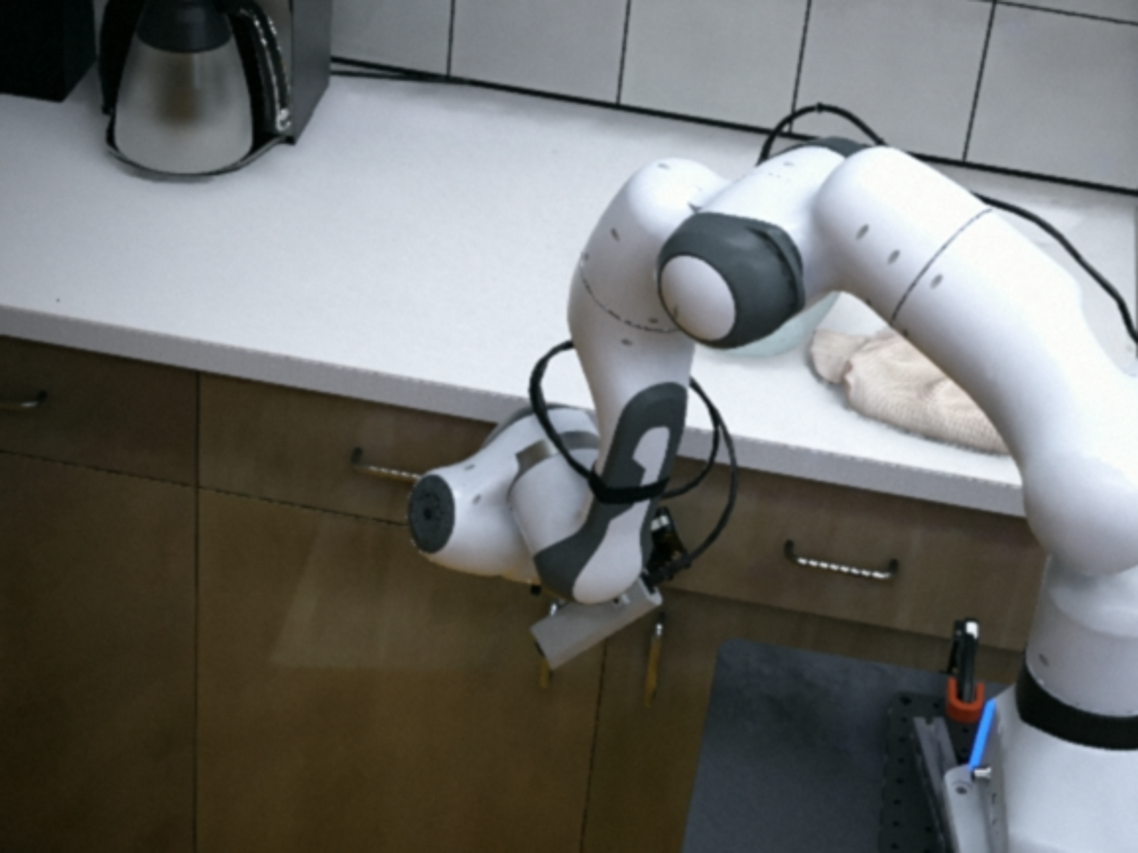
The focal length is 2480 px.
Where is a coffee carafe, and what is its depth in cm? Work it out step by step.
Position in the image: (195, 103)
Edges: (126, 61), (283, 61)
Size in the image = 283 - 126 = 157 px
Actual size ≈ 16.8 cm
Distance = focal length × actual size / size in the image = 2480 × 16.8 / 157 = 265.4 cm
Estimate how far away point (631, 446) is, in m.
1.991
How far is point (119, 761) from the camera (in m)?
2.718
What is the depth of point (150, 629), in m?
2.611
